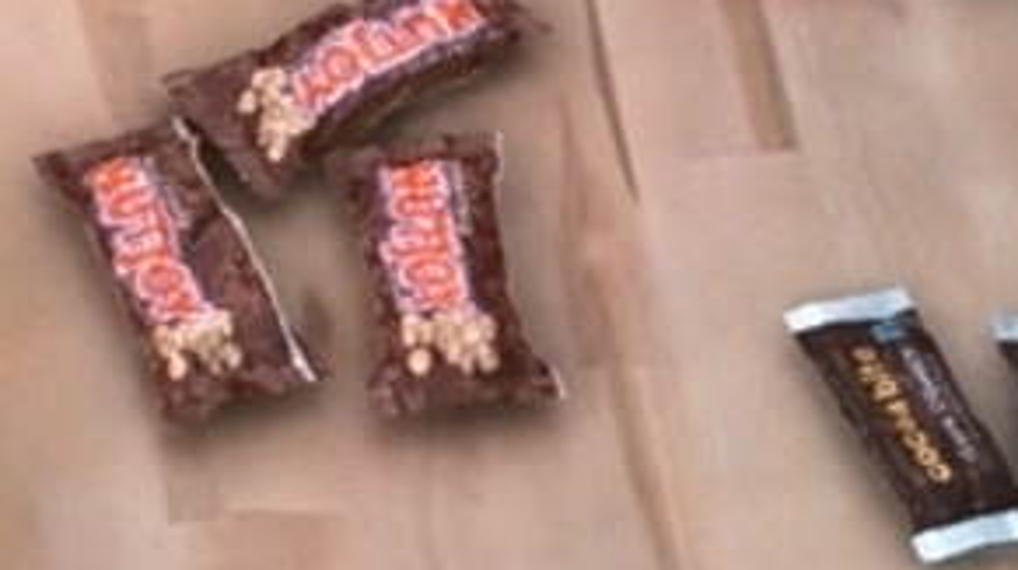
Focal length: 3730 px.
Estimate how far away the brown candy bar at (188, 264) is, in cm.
98.6
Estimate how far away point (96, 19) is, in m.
1.02
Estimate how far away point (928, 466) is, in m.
0.88
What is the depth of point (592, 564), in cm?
88.1
